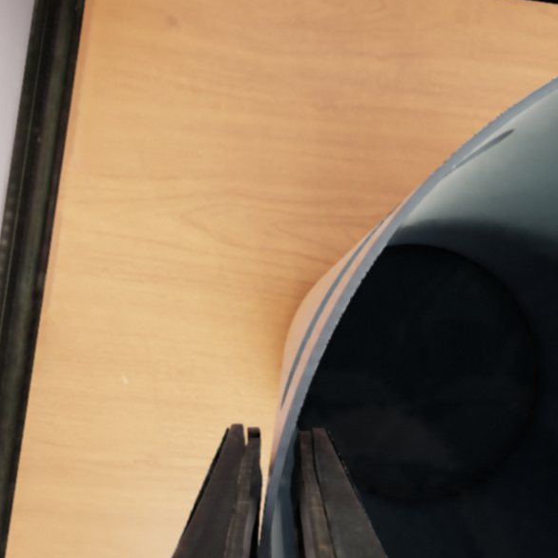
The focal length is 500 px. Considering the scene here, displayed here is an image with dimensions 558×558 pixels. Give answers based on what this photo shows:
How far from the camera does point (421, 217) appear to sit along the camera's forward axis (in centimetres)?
26.2

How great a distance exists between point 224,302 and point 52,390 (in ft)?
0.47

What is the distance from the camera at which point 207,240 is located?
15.04 inches

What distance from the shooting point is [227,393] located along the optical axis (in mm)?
383

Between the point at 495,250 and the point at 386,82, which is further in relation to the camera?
the point at 386,82

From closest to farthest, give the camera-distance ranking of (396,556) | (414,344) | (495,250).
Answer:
(396,556)
(495,250)
(414,344)

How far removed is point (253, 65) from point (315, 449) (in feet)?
1.13

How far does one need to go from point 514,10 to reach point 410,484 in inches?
14.49

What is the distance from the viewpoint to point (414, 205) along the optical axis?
0.09 metres

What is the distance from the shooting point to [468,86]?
389mm

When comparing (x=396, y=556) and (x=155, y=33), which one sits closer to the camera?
(x=396, y=556)

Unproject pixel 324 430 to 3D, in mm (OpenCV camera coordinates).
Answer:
(10, 33, 109)

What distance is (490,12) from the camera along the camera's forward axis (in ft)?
1.28

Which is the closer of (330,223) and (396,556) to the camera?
(396,556)

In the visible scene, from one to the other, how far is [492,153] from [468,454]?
290mm

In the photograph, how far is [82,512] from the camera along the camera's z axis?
14.93 inches

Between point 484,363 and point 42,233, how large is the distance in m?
0.37

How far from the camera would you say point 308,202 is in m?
0.39

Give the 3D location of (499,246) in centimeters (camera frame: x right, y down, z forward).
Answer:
(14.1, -2.1, 32.5)

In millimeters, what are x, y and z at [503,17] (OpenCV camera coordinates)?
(174, -203, 389)

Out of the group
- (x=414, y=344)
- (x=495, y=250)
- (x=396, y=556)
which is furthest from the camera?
(x=414, y=344)

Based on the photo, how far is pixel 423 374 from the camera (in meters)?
0.37

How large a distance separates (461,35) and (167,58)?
227 millimetres
